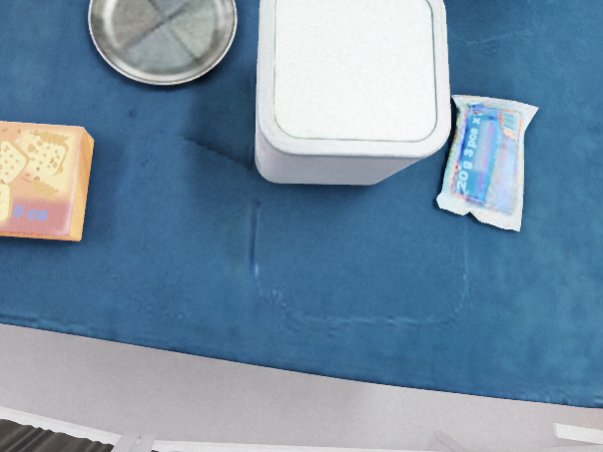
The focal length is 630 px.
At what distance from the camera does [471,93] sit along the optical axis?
0.628m

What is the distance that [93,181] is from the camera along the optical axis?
1.895 ft

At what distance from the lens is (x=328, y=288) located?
59.4 cm

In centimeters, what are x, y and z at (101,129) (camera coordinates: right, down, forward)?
(-18.6, -9.1, 58.2)

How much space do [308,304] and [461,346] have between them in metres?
0.148

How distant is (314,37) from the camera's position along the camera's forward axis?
440 millimetres

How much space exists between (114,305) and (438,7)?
1.223 ft

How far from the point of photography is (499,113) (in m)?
0.612

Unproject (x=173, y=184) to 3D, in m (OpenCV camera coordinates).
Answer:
(-0.118, -0.040, 0.586)

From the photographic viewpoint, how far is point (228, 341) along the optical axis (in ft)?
1.900

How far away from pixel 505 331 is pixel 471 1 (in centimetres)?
33.6

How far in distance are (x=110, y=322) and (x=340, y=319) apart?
20.5 centimetres

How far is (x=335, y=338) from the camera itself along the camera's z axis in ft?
1.937

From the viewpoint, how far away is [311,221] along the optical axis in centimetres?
59.7
